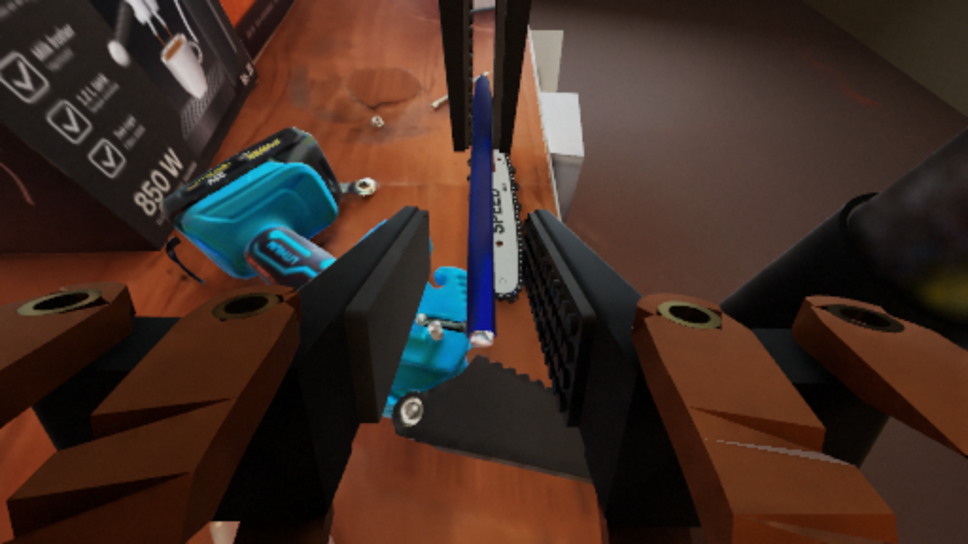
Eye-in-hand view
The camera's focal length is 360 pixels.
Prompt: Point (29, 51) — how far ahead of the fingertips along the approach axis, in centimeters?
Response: It's 14.7 centimeters.

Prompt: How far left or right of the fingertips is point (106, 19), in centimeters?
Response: I'd say 26.9 centimeters left.

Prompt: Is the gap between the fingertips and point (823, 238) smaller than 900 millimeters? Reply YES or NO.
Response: YES.

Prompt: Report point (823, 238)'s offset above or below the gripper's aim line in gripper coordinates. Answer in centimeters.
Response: The gripper should go 7.2 centimeters down.

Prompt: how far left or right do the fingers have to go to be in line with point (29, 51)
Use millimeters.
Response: Looks like 269 millimeters left.

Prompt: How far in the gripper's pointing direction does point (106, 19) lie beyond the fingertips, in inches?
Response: 8.2 inches forward.

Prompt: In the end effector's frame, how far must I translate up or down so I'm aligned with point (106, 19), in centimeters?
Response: Go 10.3 centimeters up.

